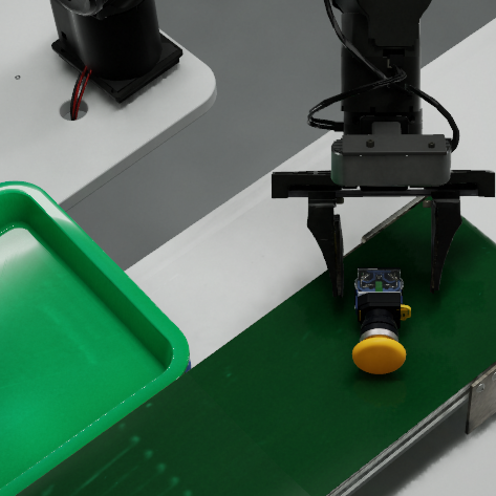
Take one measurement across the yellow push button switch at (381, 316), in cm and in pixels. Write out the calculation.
Actual span ≈ 8.1 cm
Edges: (380, 374), (383, 267)
Span in pixels = √((383 − 380)² + (374 − 267)²) = 107 px
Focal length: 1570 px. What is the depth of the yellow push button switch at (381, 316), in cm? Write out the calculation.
Distance = focal length × actual span ÷ span in pixels = 1570 × 8.1 ÷ 107 = 118.9 cm
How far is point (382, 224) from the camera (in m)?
1.21
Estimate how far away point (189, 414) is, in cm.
111.3
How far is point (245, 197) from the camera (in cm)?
131.8
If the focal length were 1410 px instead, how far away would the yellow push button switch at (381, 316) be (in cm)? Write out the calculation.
Distance = focal length × actual span ÷ span in pixels = 1410 × 8.1 ÷ 107 = 106.7 cm
